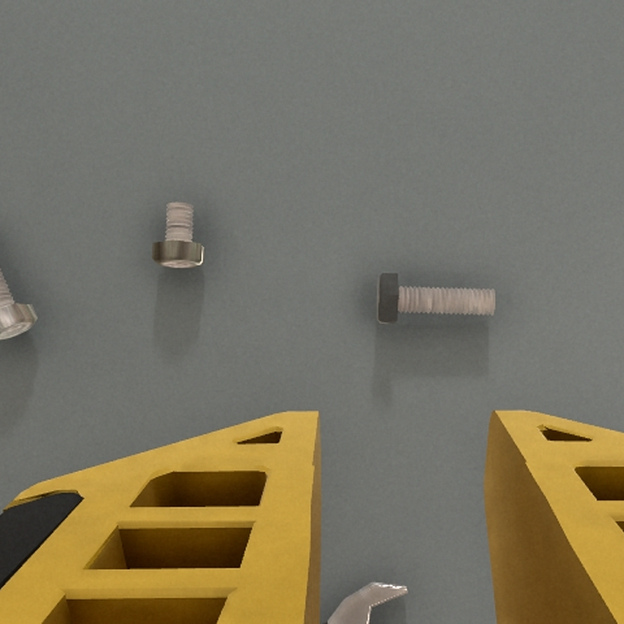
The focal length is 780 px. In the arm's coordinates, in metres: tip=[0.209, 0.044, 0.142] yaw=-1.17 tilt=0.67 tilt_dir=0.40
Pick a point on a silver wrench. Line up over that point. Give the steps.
Silver wrench: pixel (377, 594)
Going straight down, the gripper lands at: (380, 431)
Offset right in the image ≈ -0.001 m
Offset up in the image ≈ -0.035 m
Image right, in the arm's axes = (cos(yaw), sin(yaw)) = (cos(-1.17), sin(-1.17)) = (0.390, -0.921)
Image up, in the arm's axes = (-sin(yaw), cos(yaw)) = (0.921, 0.390)
Move = offset right · image right + offset up · image up = -0.001 · (0.390, -0.921) + (-0.035) · (0.921, 0.390) = (-0.033, -0.013) m
New position = tip + move = (0.209, 0.044) + (-0.033, -0.013) = (0.176, 0.031) m
Length of the move = √((-0.033)² + (-0.013)²) = 0.035 m
Lined up before the move (within 0.02 m)? 0.035 ≥ 0.02, so no
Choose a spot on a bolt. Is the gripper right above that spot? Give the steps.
Bolt: pixel (476, 298)
Going straight down, the gripper lands at: (380, 431)
Offset right in the image ≈ 0.021 m
Offset up in the image ≈ 0.028 m
Image right, in the arm's axes = (cos(yaw), sin(yaw)) = (cos(-1.17), sin(-1.17)) = (0.390, -0.921)
Image up, in the arm's axes = (-sin(yaw), cos(yaw)) = (0.921, 0.390)
Move = offset right · image right + offset up · image up = 0.021 · (0.390, -0.921) + 0.028 · (0.921, 0.390) = (0.034, -0.008) m
New position = tip + move = (0.209, 0.044) + (0.034, -0.008) = (0.243, 0.036) m
Length of the move = √(0.034² + (-0.008)²) = 0.035 m
Lined up (within 0.02 m)? 0.035 ≥ 0.02, so no
